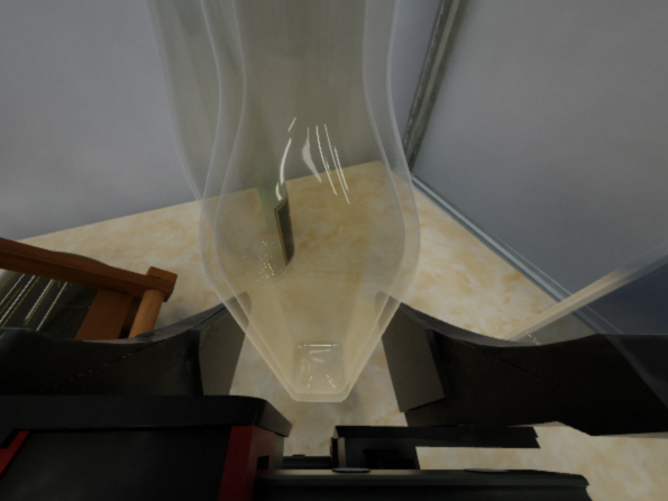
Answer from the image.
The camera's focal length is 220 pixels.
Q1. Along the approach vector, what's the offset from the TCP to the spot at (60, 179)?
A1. 21.4 centimetres

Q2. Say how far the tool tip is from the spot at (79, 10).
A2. 37.0 centimetres

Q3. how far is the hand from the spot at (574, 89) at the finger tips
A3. 39.9 centimetres

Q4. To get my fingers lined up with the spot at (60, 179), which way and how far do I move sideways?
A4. left 35.7 centimetres

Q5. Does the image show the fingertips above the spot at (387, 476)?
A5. yes

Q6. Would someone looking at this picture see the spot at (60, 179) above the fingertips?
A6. yes

